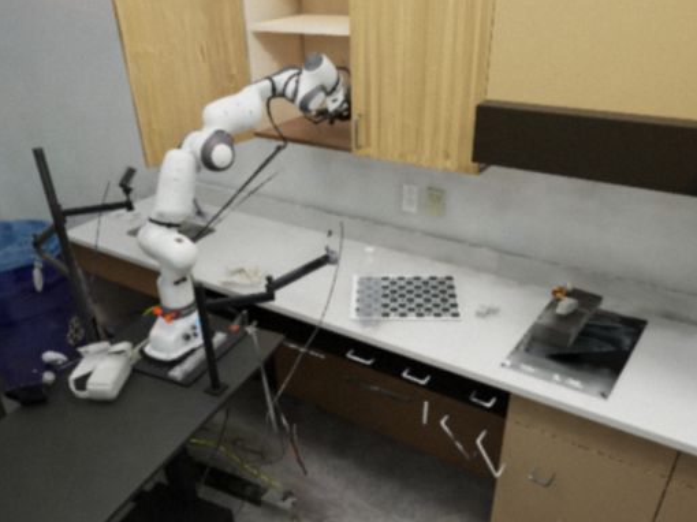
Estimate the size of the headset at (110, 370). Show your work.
True span ≈ 16.8 cm
Edges: (75, 369), (130, 372)
Span in the image = √((130 − 75)² + (372 − 369)²) = 55 px
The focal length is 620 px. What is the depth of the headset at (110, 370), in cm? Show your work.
Distance from the camera = focal length × true span ÷ span in the image = 620 × 16.8 ÷ 55 = 189.4 cm
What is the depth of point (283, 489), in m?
2.667
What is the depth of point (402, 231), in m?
2.535
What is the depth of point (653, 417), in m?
1.671
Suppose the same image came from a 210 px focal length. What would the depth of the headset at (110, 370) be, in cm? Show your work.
Distance from the camera = focal length × true span ÷ span in the image = 210 × 16.8 ÷ 55 = 64.1 cm
